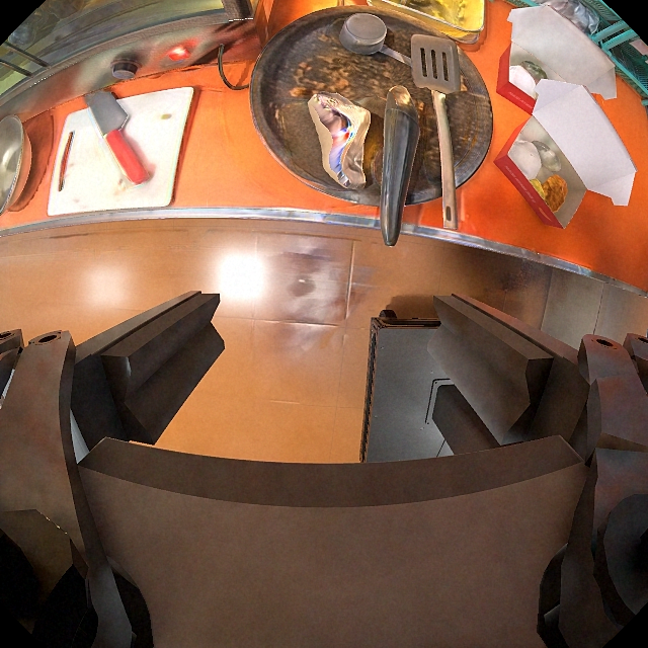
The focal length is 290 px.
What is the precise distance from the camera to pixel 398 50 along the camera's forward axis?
0.303 m

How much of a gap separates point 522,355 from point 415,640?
54 mm

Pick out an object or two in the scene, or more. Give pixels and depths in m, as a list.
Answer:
- appliance [156,59]: 0.267 m
- slotted spatula [435,44]: 0.274 m
- white cutting board [156,136]: 0.347 m
- crumpled plastic bag [337,136]: 0.277 m
- grey round container [357,38]: 0.270 m
- red food box [586,145]: 0.274 m

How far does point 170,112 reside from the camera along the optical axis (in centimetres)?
33.7

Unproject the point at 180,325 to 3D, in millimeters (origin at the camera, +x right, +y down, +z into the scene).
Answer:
(-36, 0, 69)

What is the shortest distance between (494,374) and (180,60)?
0.544m

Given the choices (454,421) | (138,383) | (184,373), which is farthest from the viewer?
(454,421)

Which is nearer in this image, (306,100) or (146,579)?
(146,579)

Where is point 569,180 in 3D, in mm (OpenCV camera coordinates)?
(448, -262, 358)

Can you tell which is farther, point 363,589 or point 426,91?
point 426,91

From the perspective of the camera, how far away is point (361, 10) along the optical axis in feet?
0.862

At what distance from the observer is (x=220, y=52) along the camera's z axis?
265mm

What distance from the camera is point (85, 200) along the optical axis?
364 millimetres

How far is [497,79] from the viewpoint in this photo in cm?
33.2

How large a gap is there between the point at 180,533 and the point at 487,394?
7.0cm

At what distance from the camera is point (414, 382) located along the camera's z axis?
0.900 meters

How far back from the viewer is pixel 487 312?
2.96 inches

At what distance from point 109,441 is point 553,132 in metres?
0.588
